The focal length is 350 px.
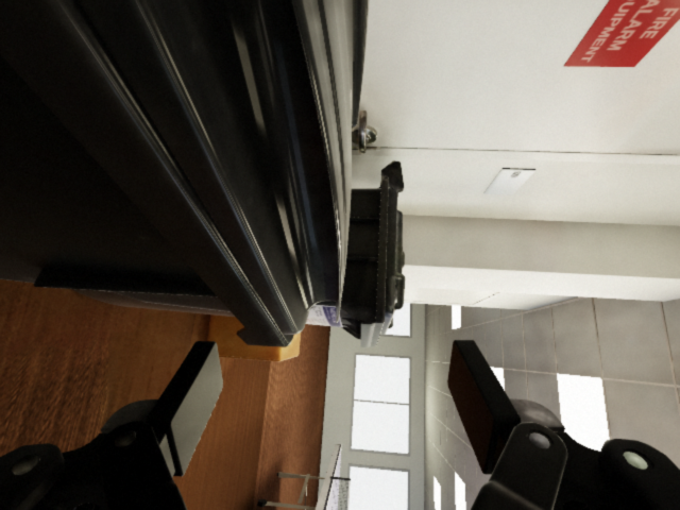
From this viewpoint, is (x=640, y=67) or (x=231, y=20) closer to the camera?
(x=231, y=20)

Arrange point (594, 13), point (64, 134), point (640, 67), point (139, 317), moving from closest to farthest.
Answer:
point (64, 134), point (594, 13), point (640, 67), point (139, 317)

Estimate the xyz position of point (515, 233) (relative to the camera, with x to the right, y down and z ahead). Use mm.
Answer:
(840, -104, 1658)

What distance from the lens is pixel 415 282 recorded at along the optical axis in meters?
1.994

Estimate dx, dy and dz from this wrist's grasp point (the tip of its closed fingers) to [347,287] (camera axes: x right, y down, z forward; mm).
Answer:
(24, 53, 811)

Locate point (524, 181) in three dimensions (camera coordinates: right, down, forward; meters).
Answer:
(0.700, -0.280, 1.317)

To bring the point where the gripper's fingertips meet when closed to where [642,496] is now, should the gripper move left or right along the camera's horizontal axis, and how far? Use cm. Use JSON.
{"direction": "right", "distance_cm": 6.2}

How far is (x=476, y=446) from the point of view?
0.103 m

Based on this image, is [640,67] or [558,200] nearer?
[640,67]

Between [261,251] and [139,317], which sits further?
[139,317]

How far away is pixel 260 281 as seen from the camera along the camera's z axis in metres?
0.225

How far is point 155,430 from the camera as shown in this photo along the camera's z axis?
0.298 feet

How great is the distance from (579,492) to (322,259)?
227mm

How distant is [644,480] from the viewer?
7.2 cm

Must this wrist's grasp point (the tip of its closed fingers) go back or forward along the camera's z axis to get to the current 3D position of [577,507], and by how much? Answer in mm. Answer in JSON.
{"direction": "back", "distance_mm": 59}

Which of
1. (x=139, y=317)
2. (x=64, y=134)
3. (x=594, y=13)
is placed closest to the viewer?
(x=64, y=134)

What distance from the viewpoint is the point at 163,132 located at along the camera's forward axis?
0.387 ft

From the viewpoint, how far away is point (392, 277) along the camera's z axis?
3.164 feet

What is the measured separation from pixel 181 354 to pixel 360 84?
1.747 metres

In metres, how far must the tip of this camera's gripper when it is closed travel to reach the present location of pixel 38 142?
0.156

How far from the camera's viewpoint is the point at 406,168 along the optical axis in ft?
4.261

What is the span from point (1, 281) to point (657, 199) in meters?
2.222

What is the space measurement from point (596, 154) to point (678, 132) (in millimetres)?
190

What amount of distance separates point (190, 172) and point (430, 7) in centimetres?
75.8

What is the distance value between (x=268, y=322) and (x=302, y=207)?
0.119m

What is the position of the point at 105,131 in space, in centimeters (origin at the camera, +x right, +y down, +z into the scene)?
(-7.9, -4.1, 11.6)

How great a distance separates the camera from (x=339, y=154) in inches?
6.99
